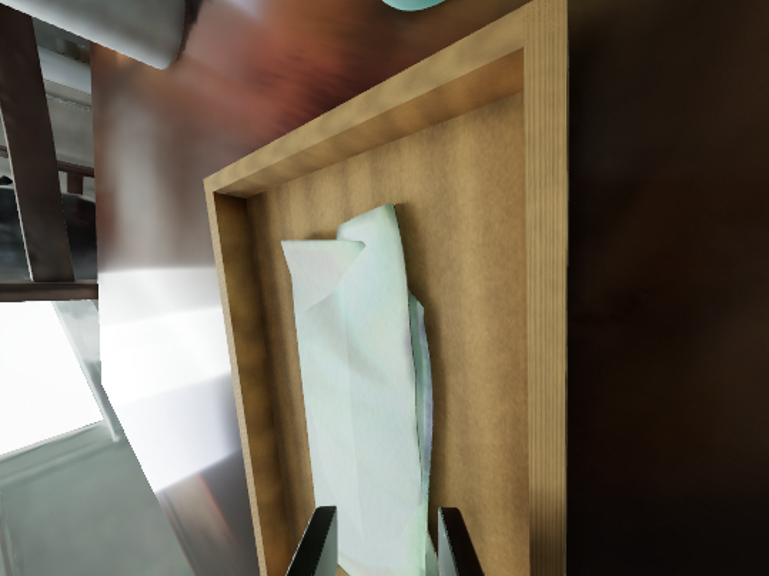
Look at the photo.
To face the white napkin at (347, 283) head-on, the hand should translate seventeen millimetres left and eighty-five millimetres up.
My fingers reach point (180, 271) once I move one hundred seventy-nine millimetres left, one hundred thirteen millimetres up and one hundred thirty-seven millimetres forward.
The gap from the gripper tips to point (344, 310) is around eighty millimetres.
